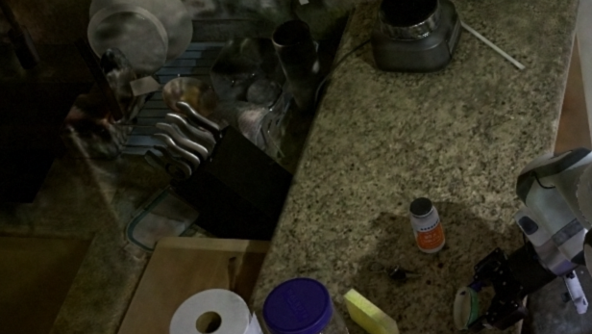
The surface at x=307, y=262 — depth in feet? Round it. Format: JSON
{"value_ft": 8}
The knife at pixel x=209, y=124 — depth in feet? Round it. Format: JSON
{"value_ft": 8}
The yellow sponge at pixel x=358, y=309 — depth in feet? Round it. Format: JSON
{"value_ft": 7}
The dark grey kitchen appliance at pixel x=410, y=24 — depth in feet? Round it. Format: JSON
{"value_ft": 9}
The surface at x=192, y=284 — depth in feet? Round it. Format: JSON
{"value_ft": 8}
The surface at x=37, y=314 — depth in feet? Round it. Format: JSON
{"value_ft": 10}
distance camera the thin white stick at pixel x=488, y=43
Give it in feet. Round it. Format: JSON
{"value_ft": 9}
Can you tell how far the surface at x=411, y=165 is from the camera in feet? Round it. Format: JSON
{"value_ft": 8}
